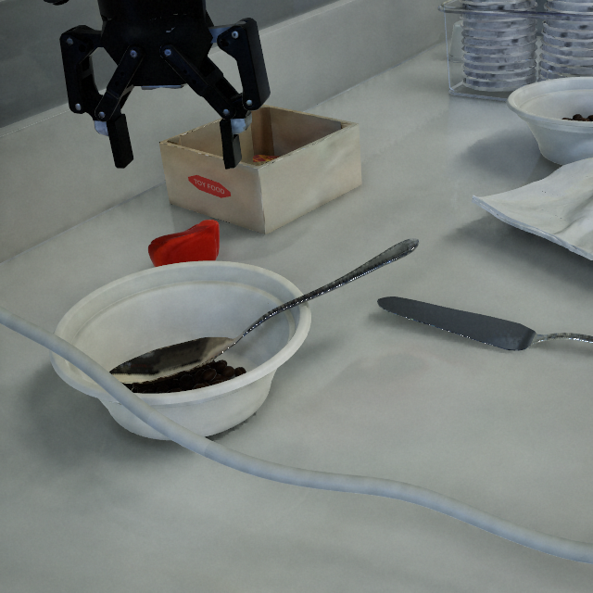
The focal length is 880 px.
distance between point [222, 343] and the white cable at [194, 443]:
135 mm
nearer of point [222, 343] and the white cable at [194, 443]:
the white cable at [194, 443]
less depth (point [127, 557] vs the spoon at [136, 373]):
point [127, 557]
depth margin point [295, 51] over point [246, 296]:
437 mm
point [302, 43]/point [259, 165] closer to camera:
point [259, 165]
